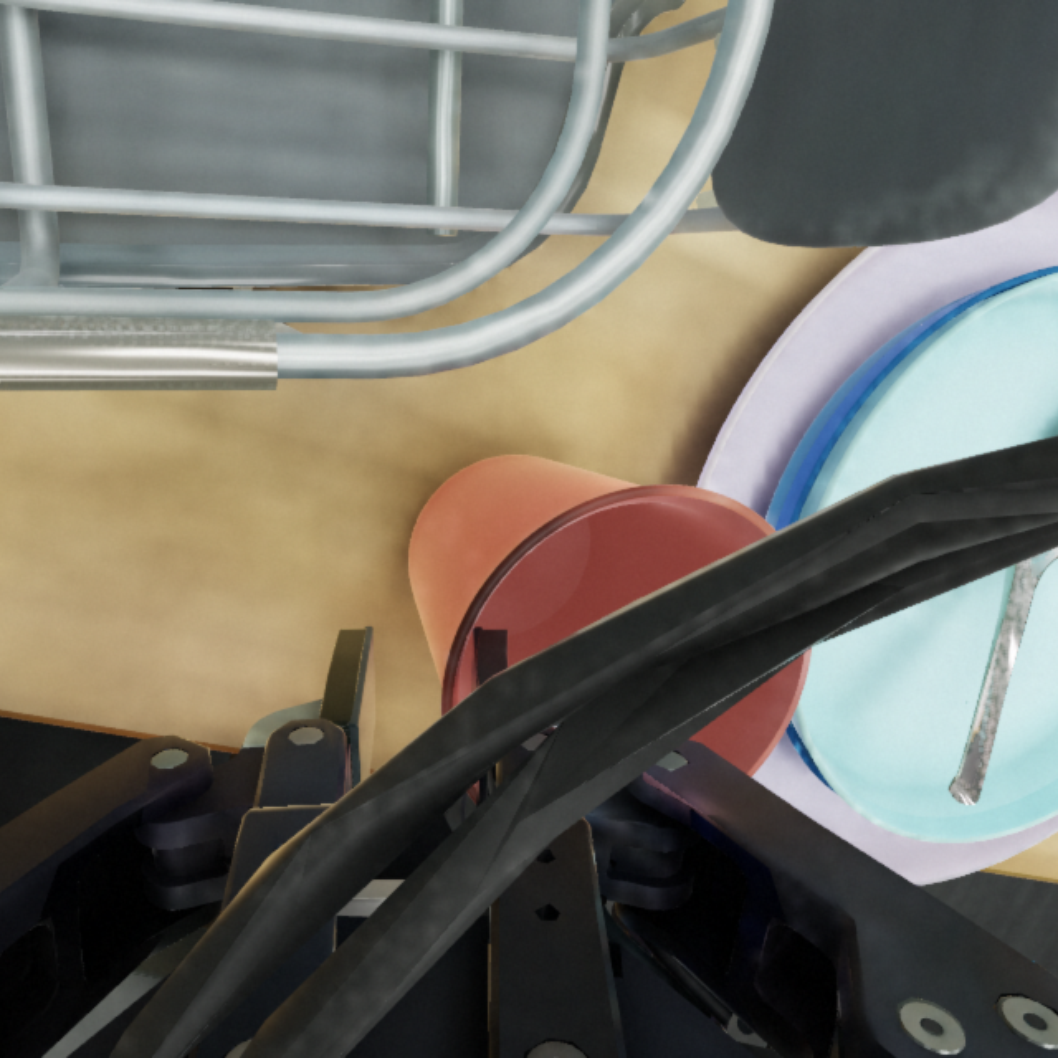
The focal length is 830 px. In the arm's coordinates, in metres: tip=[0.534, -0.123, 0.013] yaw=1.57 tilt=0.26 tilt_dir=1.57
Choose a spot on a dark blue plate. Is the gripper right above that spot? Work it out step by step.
Dark blue plate: at (903, 344)
Where the gripper would land: (368, 566)
Error right in the picture ≈ 0.148 m
Error up in the picture ≈ 0.058 m
Picture right, in the arm's axes = (cos(yaw), sin(yaw)) = (cos(1.57), sin(1.57)) = (0.001, 1.000)
Picture up, in the arm's axes = (-sin(yaw), cos(yaw)) = (-1.000, 0.001)
Move = error right × picture right + error up × picture up = 0.148 × (0.001, 1.000) + 0.058 × (-1.000, 0.001) = (-0.058, 0.148) m
Goal = tip + move = (0.534, -0.123) + (-0.058, 0.148) = (0.476, 0.025) m
Length of the move = √((-0.058)² + 0.148²) = 0.159 m
Lined up (within 0.02 m)? 0.159 ≥ 0.02, so no
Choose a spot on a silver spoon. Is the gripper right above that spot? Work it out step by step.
Silver spoon: at (961, 786)
Where the gripper would land: (368, 566)
Error right in the picture ≈ 0.146 m
Error up in the picture ≈ -0.052 m
Picture right, in the arm's axes = (cos(yaw), sin(yaw)) = (cos(1.57), sin(1.57)) = (0.001, 1.000)
Picture up, in the arm's axes = (-sin(yaw), cos(yaw)) = (-1.000, 0.001)
Move = error right × picture right + error up × picture up = 0.146 × (0.001, 1.000) + (-0.052) × (-1.000, 0.001) = (0.052, 0.146) m
Goal = tip + move = (0.534, -0.123) + (0.052, 0.146) = (0.586, 0.023) m
Length of the move = √(0.052² + 0.146²) = 0.155 m
Lined up (within 0.02 m)? 0.155 ≥ 0.02, so no
